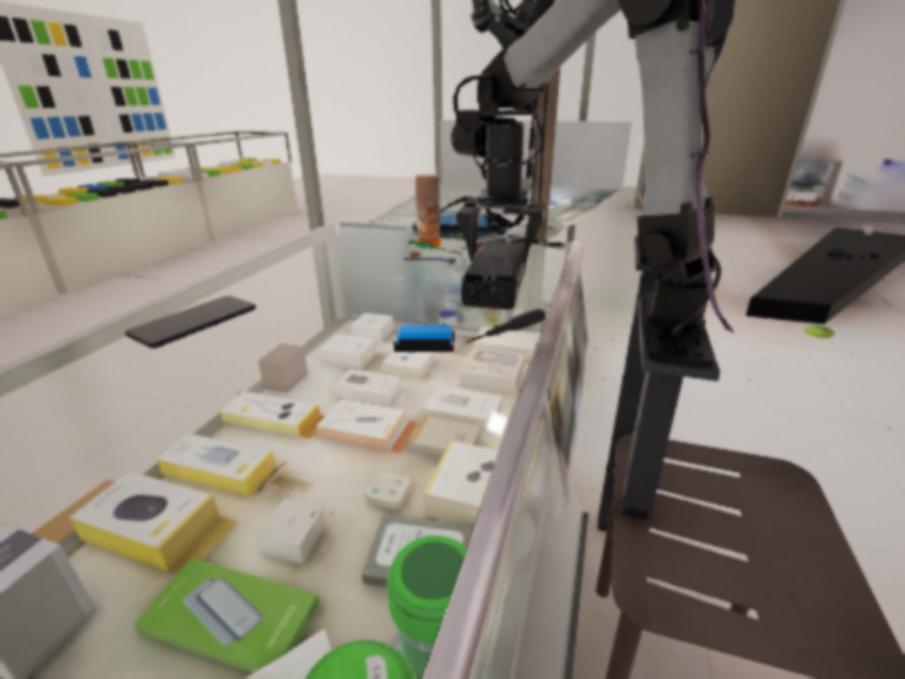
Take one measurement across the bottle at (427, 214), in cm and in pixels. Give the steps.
True span ≈ 13.5 cm
Endpoints: (427, 173), (427, 240)
Apparent span = 240 − 173 = 67 px
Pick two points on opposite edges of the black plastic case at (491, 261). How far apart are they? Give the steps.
True span ≈ 8.2 cm
Endpoints: (472, 260), (522, 264)
Apparent span = √((522 − 472)² + (264 − 260)²) = 50 px
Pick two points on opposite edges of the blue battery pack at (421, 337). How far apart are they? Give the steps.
True span ≈ 7.1 cm
Endpoints: (398, 337), (454, 337)
Apparent span = 454 − 398 = 56 px
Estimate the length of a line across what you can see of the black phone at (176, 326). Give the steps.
True span ≈ 15.9 cm
Endpoints: (136, 341), (247, 301)
Apparent span = √((247 − 136)² + (341 − 301)²) = 118 px
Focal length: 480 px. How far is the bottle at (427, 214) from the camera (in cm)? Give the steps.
Depth = focal length × true span ÷ apparent span = 480 × 13.5 ÷ 67 = 96.7 cm
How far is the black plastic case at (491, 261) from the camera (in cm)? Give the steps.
Depth = focal length × true span ÷ apparent span = 480 × 8.2 ÷ 50 = 78.7 cm
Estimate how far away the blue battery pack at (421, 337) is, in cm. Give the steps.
Depth = focal length × true span ÷ apparent span = 480 × 7.1 ÷ 56 = 60.9 cm
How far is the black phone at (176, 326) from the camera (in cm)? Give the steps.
Depth = focal length × true span ÷ apparent span = 480 × 15.9 ÷ 118 = 64.7 cm
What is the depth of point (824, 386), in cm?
189.5
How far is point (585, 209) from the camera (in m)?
1.613
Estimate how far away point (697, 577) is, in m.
0.664
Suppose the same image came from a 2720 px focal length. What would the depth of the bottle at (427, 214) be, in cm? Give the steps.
Depth = focal length × true span ÷ apparent span = 2720 × 13.5 ÷ 67 = 548.1 cm
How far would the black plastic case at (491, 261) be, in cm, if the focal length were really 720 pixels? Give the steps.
Depth = focal length × true span ÷ apparent span = 720 × 8.2 ÷ 50 = 118.1 cm
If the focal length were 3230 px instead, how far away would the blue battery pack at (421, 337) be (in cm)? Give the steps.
Depth = focal length × true span ÷ apparent span = 3230 × 7.1 ÷ 56 = 409.5 cm
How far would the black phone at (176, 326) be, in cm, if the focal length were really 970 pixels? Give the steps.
Depth = focal length × true span ÷ apparent span = 970 × 15.9 ÷ 118 = 130.7 cm
